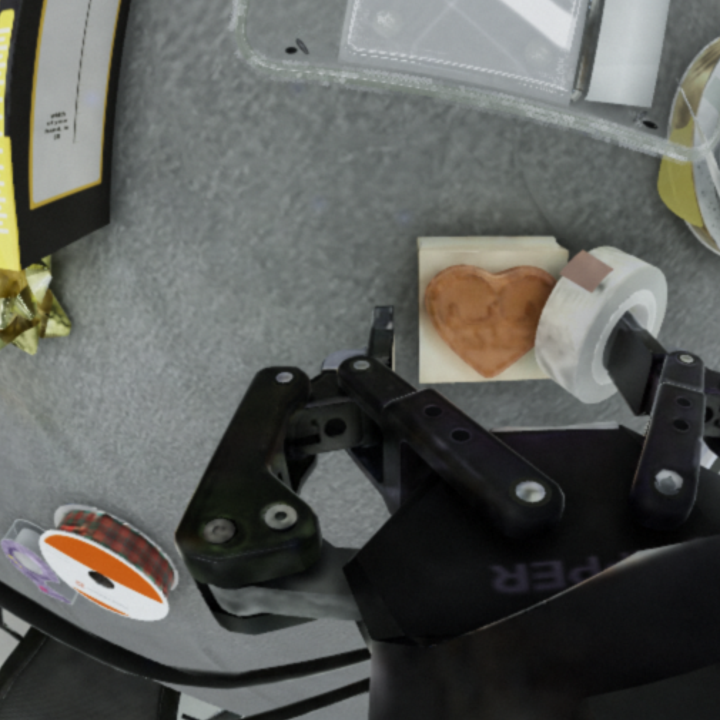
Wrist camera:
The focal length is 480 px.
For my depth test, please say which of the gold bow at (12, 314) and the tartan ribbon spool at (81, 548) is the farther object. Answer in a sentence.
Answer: That would be the tartan ribbon spool.
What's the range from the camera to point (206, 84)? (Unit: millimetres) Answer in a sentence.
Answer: I'd say 142 mm.
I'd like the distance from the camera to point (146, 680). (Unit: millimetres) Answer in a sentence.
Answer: I'd say 922 mm.
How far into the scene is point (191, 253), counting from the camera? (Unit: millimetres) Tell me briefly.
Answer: 174 mm from the camera.
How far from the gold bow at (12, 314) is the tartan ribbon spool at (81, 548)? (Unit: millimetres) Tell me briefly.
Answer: Looks like 161 mm.
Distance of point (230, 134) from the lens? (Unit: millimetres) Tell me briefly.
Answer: Roughly 151 mm from the viewpoint.
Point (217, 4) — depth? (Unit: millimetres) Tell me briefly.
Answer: Approximately 127 mm.
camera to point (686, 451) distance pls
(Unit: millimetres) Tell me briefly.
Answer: Roughly 74 mm.
